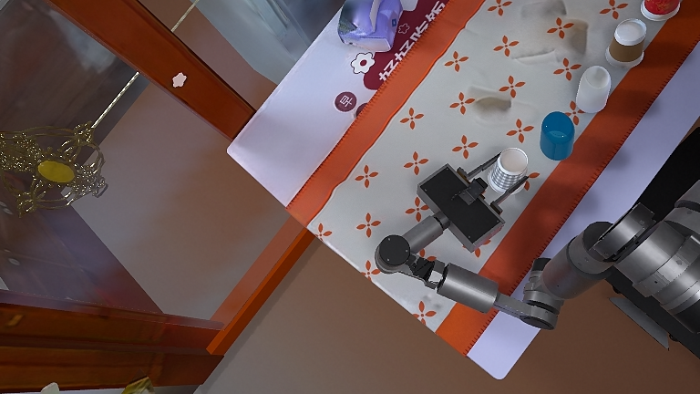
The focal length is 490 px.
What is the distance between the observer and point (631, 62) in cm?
103.5

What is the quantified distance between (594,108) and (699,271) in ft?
1.936

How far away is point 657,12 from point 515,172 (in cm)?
50.5

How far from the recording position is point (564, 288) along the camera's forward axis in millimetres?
715

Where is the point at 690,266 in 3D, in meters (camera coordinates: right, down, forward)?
(0.363, 0.074, 0.520)

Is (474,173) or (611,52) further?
(611,52)

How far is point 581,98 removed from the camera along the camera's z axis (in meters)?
1.025

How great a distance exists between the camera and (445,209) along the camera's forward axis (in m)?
0.921

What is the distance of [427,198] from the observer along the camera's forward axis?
0.945 meters

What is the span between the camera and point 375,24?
122.7cm

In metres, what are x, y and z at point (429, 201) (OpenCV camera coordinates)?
(0.155, 0.008, 0.945)

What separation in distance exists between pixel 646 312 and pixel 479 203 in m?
0.683

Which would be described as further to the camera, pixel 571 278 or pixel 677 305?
pixel 571 278

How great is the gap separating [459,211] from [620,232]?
1.261 ft

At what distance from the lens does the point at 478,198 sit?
92.6cm

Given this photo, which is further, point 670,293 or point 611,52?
point 611,52

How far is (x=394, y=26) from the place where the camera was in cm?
125.5

